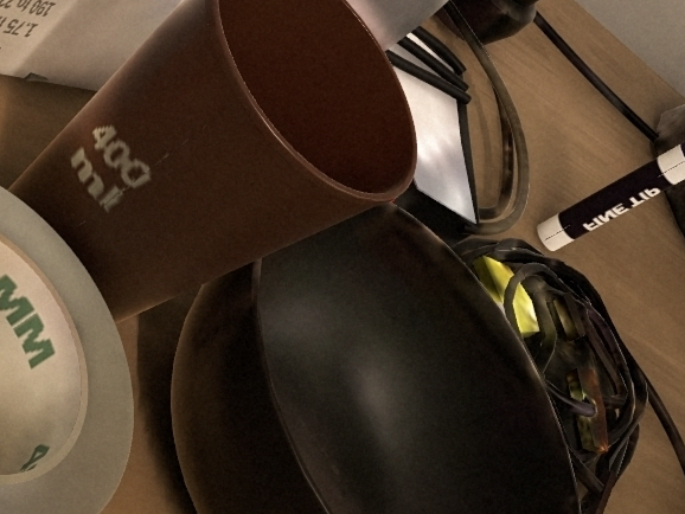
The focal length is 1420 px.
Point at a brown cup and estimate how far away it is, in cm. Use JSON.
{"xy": [269, 140], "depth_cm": 37.7}
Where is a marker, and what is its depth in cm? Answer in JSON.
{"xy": [583, 214], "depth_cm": 77.1}
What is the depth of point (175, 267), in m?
0.42
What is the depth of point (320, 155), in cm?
45.3
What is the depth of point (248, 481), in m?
0.43
